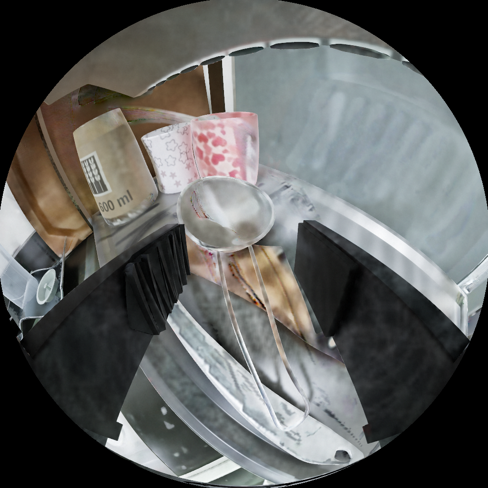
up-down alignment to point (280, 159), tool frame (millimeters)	up by 80
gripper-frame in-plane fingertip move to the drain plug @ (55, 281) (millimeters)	left by 247; down by 57
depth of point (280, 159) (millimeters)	299
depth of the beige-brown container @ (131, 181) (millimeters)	153
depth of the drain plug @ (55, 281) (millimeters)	119
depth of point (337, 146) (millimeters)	202
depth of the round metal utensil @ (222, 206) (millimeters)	156
